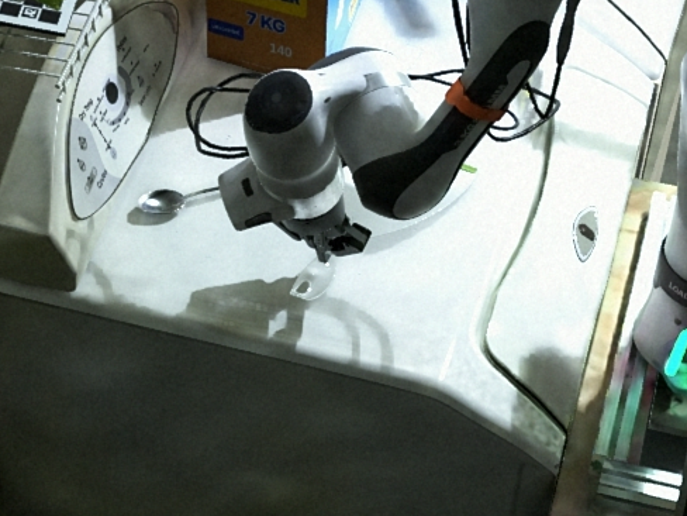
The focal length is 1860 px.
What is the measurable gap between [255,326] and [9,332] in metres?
0.308

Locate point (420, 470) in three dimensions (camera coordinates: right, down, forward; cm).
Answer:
(8.9, 24.6, 215.1)

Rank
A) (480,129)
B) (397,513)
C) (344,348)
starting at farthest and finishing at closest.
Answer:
(397,513) → (344,348) → (480,129)

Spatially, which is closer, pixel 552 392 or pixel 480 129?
pixel 480 129

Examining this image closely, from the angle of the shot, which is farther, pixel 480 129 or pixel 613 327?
pixel 613 327

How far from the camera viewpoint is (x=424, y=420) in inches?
82.06

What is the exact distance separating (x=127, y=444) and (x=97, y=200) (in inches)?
12.81

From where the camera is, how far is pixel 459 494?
2163 millimetres

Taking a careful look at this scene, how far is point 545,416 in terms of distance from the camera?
6.877 feet

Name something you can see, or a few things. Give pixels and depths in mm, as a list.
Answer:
- metal spoon (162, 196): 2205 mm

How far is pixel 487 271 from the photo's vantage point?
216.2 centimetres

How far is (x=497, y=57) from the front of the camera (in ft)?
5.732

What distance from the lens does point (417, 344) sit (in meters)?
2.073

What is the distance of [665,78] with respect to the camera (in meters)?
2.613

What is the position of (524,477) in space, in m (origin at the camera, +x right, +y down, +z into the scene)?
(0.206, 0.249, 2.106)

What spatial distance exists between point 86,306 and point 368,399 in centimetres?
33.4

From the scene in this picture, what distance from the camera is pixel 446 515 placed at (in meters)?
2.199

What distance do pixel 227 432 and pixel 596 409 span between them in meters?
0.437
